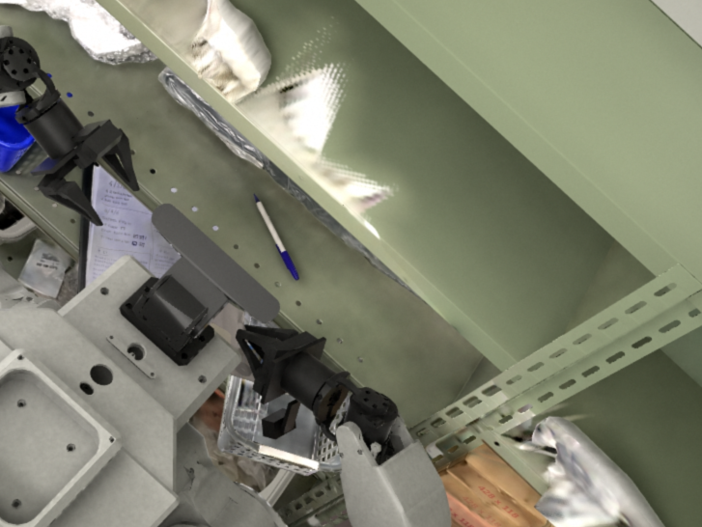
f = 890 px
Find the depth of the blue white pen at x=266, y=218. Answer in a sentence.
In camera coordinates, the blue white pen at x=266, y=218 has a depth of 130.0 cm.
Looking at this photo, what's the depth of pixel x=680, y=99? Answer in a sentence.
In this image, the depth of pixel x=680, y=99 is roughly 101.2 cm.
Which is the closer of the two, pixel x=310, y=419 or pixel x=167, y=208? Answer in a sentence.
The nearer to the camera, of pixel x=310, y=419 and pixel x=167, y=208, is pixel x=167, y=208.
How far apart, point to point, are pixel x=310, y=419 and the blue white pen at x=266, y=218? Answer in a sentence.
From pixel x=310, y=419 to the blue white pen at x=266, y=218 it is 37.1 cm.
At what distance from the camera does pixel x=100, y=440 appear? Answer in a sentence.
Looking through the camera, pixel x=100, y=440 is about 77.5 cm away.
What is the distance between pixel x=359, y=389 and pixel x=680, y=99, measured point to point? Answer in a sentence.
Pixel x=359, y=389 and pixel x=680, y=99 sit about 49.9 cm from each other.
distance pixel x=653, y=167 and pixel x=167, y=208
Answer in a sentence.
In the real scene, pixel x=653, y=167 and pixel x=167, y=208 are separated by 51.3 cm, point to point.
